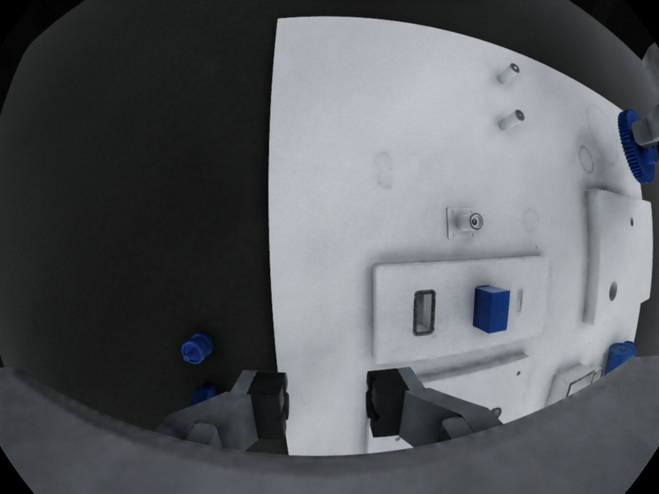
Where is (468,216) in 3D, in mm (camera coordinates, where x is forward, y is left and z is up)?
(118, -69, 15)

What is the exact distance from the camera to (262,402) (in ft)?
0.211

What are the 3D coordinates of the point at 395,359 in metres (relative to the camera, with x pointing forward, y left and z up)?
(0.124, -0.034, -0.057)

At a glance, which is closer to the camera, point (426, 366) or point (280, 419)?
point (280, 419)

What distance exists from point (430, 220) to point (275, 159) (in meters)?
0.086

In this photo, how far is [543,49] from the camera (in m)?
0.141

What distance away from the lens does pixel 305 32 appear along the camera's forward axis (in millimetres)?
128

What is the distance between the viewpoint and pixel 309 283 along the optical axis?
0.428 feet

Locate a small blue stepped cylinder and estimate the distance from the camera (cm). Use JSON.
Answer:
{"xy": [199, 349], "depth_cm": 12.0}

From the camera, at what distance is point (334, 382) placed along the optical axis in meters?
0.132

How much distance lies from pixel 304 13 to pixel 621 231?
30.5cm

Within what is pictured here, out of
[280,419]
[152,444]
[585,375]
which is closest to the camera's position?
[152,444]

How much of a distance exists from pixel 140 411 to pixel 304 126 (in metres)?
0.224

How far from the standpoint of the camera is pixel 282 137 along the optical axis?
129mm

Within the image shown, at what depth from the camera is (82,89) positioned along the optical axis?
12.6cm

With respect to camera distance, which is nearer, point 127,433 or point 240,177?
point 127,433

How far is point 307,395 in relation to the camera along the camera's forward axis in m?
0.131

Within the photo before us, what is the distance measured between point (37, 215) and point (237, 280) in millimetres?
209
